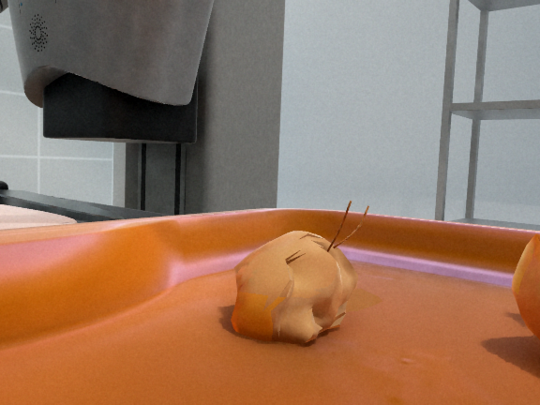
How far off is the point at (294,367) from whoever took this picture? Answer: about 10.2 cm
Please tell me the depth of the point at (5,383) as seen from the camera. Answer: about 9.0 cm
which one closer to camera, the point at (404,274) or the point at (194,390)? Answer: the point at (194,390)
